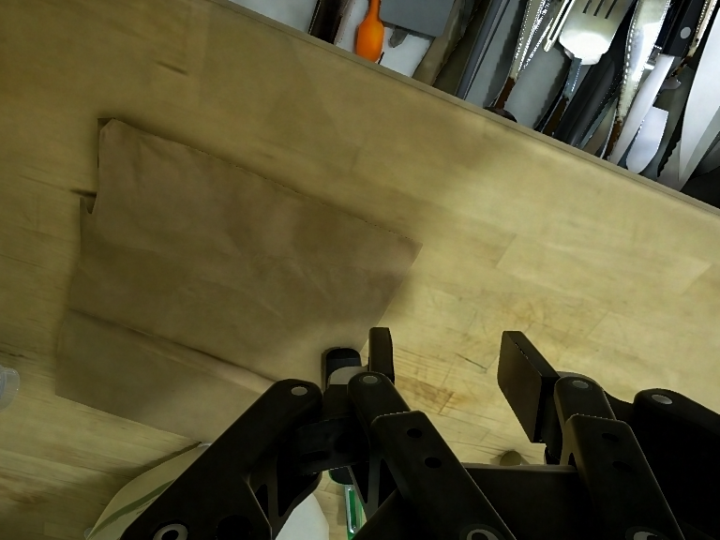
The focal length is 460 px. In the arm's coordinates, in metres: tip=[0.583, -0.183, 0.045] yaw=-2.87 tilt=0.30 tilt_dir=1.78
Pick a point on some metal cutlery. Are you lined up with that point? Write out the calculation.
Metal cutlery: at (645, 33)
Going straight down, the gripper lands at: (422, 241)
Error right in the image ~ 0.165 m
Error up in the image ~ 0.087 m
Image right, in the arm's axes = (cos(yaw), sin(yaw)) = (cos(-2.87), sin(-2.87)) = (-0.963, -0.268)
Image up, in the arm's axes = (-sin(yaw), cos(yaw)) = (0.268, -0.963)
Move = error right * image right + error up * image up = 0.165 * (-0.963, -0.268) + 0.087 * (0.268, -0.963) = (-0.136, -0.128) m
Target = tip + move = (0.583, -0.183) + (-0.136, -0.128) = (0.447, -0.311) m
Distance to move = sqrt((-0.136)**2 + (-0.128)**2) = 0.187 m
Lined up (within 0.02 m)? 0.187 >= 0.02, so no
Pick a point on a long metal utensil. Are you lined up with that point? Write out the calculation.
Long metal utensil: at (537, 6)
Going straight down, the gripper lands at: (422, 241)
Error right in the image ~ 0.086 m
Error up in the image ~ 0.102 m
Image right, in the arm's axes = (cos(yaw), sin(yaw)) = (cos(-2.87), sin(-2.87)) = (-0.963, -0.268)
Image up, in the arm's axes = (-sin(yaw), cos(yaw)) = (0.268, -0.963)
Move = error right * image right + error up * image up = 0.086 * (-0.963, -0.268) + 0.102 * (0.268, -0.963) = (-0.055, -0.121) m
Target = tip + move = (0.583, -0.183) + (-0.055, -0.121) = (0.528, -0.304) m
Distance to move = sqrt((-0.055)**2 + (-0.121)**2) = 0.133 m
Lined up (within 0.02 m)? 0.133 >= 0.02, so no
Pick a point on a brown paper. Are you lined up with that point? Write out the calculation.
Brown paper: at (162, 249)
Going straight down, the gripper lands at: (422, 241)
Error right in the image ~ -0.138 m
Error up in the image ~ -0.009 m
Image right, in the arm's axes = (cos(yaw), sin(yaw)) = (cos(-2.87), sin(-2.87)) = (-0.963, -0.268)
Image up, in the arm's axes = (-sin(yaw), cos(yaw)) = (0.268, -0.963)
Move = error right * image right + error up * image up = -0.138 * (-0.963, -0.268) + (-0.009) * (0.268, -0.963) = (0.130, 0.046) m
Target = tip + move = (0.583, -0.183) + (0.130, 0.046) = (0.713, -0.137) m
Distance to move = sqrt(0.130**2 + 0.046**2) = 0.138 m
Lined up (within 0.02 m)? 0.138 >= 0.02, so no
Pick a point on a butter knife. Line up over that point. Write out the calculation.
Butter knife: at (651, 131)
Going straight down, the gripper lands at: (422, 241)
Error right in the image ~ 0.200 m
Error up in the image ~ 0.015 m
Image right, in the arm's axes = (cos(yaw), sin(yaw)) = (cos(-2.87), sin(-2.87)) = (-0.963, -0.268)
Image up, in the arm's axes = (-sin(yaw), cos(yaw)) = (0.268, -0.963)
Move = error right * image right + error up * image up = 0.200 * (-0.963, -0.268) + 0.015 * (0.268, -0.963) = (-0.189, -0.068) m
Target = tip + move = (0.583, -0.183) + (-0.189, -0.068) = (0.394, -0.251) m
Distance to move = sqrt((-0.189)**2 + (-0.068)**2) = 0.201 m
Lined up before the move (within 0.02 m)? 0.201 >= 0.02, so no
